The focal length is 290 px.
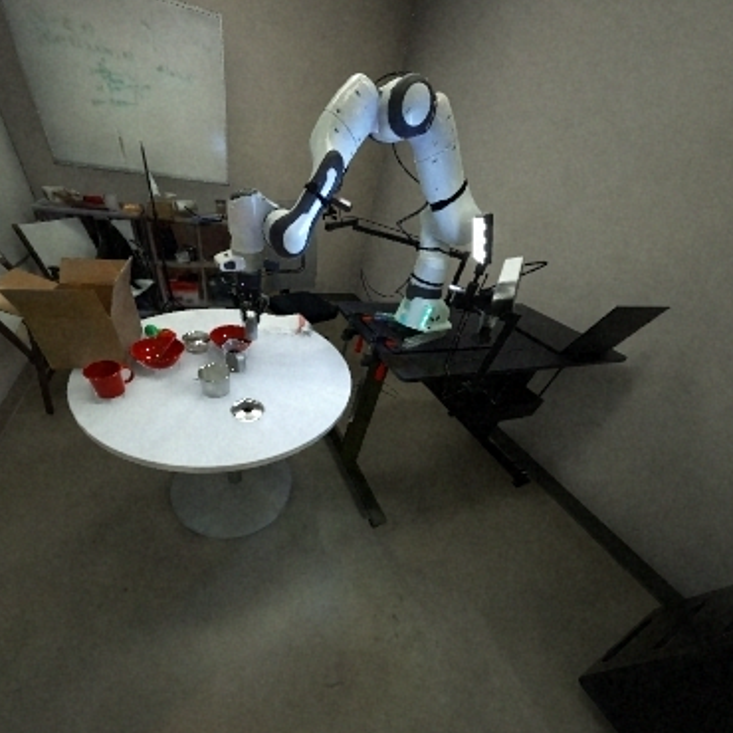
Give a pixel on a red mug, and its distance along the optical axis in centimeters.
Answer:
(113, 387), 69.6 centimeters

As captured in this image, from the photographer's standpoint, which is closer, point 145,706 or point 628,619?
point 145,706

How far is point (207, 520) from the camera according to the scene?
1.12m

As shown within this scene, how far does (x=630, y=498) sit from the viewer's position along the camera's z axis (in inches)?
62.24

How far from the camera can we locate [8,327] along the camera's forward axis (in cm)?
112.8

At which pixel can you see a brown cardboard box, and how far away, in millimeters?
[76, 339], 726 millimeters

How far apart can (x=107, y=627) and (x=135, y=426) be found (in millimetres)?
796

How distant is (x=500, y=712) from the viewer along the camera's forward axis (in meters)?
0.92

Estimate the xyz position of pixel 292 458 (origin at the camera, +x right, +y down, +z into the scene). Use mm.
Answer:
(-461, 563, 1564)

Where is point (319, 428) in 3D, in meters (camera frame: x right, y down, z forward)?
(-0.158, 0.203, 0.831)

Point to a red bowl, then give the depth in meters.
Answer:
(149, 345), 0.899 meters

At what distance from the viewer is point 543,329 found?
1.60 metres

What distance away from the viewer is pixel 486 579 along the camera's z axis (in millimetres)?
1306

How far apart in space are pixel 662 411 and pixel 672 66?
134.0 cm

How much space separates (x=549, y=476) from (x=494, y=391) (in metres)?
0.73

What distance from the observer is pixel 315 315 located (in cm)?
213.3

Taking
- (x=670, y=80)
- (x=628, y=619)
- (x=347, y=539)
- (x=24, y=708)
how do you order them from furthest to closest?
(x=670, y=80) > (x=628, y=619) > (x=347, y=539) > (x=24, y=708)

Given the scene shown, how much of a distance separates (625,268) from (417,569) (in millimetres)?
1645

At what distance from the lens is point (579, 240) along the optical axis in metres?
1.80

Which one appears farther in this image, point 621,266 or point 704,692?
point 621,266
